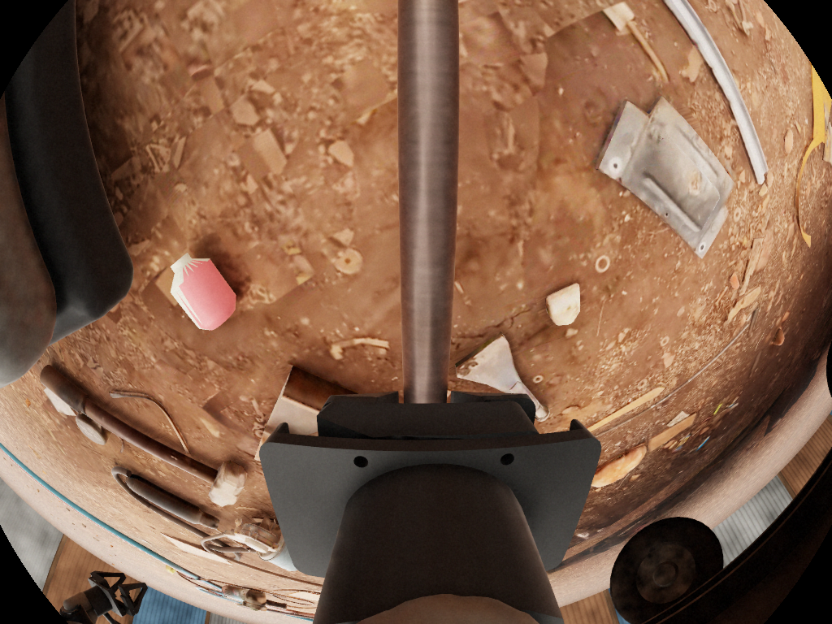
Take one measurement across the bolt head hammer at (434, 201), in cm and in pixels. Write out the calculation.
Actual size ≈ 2.3 cm
Endpoints: (398, 201), (457, 201)
Size in the image = 457 - 398 = 59 px
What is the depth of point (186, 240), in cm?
21.3
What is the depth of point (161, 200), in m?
0.193
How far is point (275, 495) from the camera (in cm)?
8.2
